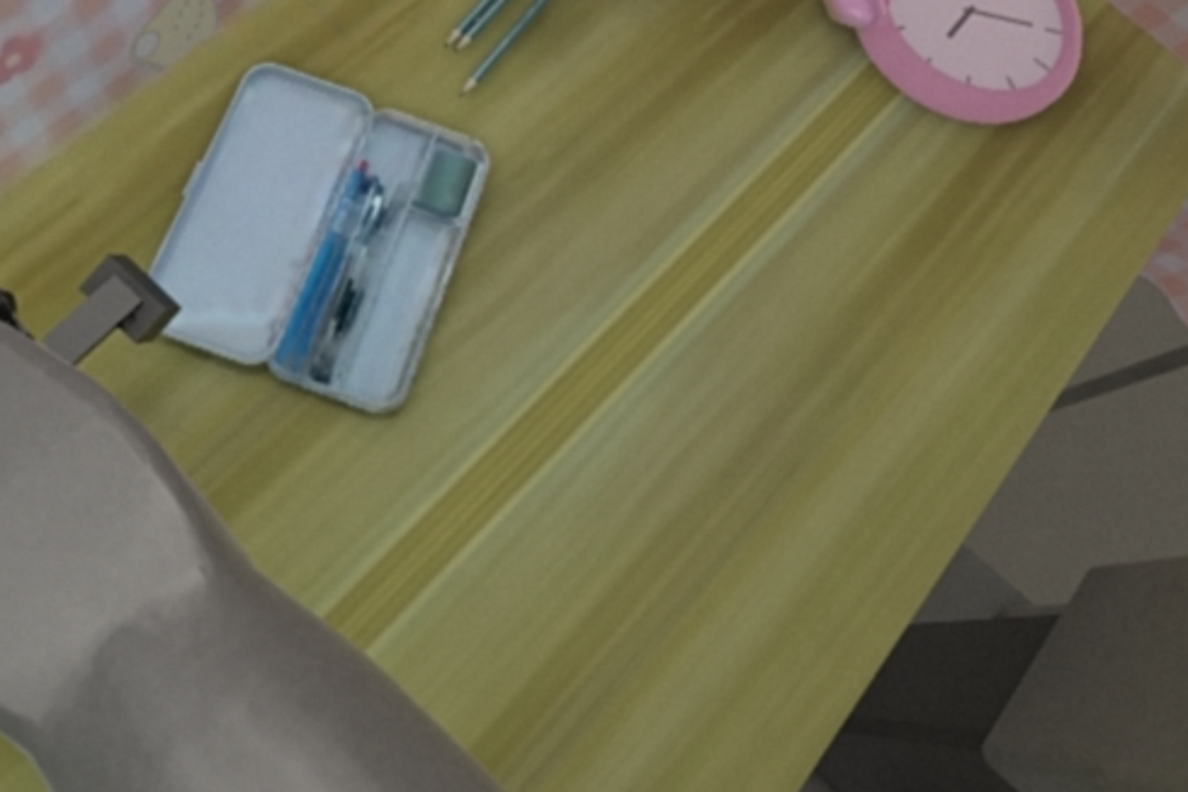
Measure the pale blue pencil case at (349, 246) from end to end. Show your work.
True size ≈ 18.5 cm
Edges: (187, 186), (446, 283)
Size in pixels = √((446 - 187)² + (283 - 186)²) = 277 px
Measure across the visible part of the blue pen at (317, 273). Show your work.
True size ≈ 15.2 cm
Edges: (279, 364), (365, 160)
Size in pixels = √((365 - 279)² + (364 - 160)²) = 221 px
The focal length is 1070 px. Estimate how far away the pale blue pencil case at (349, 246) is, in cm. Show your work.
Distance = focal length · true size / size in pixels = 1070 · 18.5 / 277 = 71.5 cm
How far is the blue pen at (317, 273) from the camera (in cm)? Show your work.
Distance = focal length · true size / size in pixels = 1070 · 15.2 / 221 = 73.6 cm
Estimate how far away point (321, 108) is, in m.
0.75
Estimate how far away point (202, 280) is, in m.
0.70
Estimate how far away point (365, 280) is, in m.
0.72
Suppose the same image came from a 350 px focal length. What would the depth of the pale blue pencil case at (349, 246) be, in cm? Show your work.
Distance = focal length · true size / size in pixels = 350 · 18.5 / 277 = 23.4 cm
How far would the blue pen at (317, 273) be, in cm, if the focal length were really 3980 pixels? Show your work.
Distance = focal length · true size / size in pixels = 3980 · 15.2 / 221 = 273.7 cm
